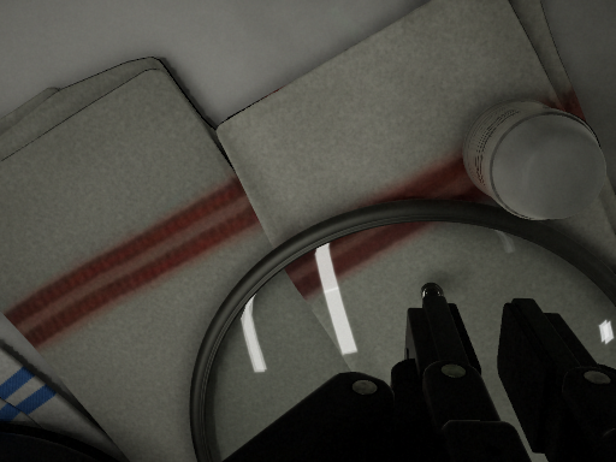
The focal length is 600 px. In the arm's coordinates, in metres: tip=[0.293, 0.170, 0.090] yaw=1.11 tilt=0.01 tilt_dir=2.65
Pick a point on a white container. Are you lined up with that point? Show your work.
White container: pixel (478, 147)
Going straight down, the gripper lands at: (426, 220)
Offset right in the picture: about 0.017 m
Offset up in the picture: about 0.038 m
Picture right, in the arm's axes = (cos(yaw), sin(yaw)) = (cos(1.11), sin(1.11)) = (0.445, 0.896)
Picture up, in the arm's axes = (-sin(yaw), cos(yaw)) = (-0.896, 0.445)
Move = offset right * picture right + offset up * picture up = 0.017 * (0.445, 0.896) + 0.038 * (-0.896, 0.445) = (-0.026, 0.032) m
New position = tip + move = (0.293, 0.170) + (-0.026, 0.032) = (0.267, 0.202) m
Distance to move = sqrt((-0.026)^2 + 0.032^2) = 0.041 m
Lined up (within 0.02 m)? 0.041 >= 0.02, so no
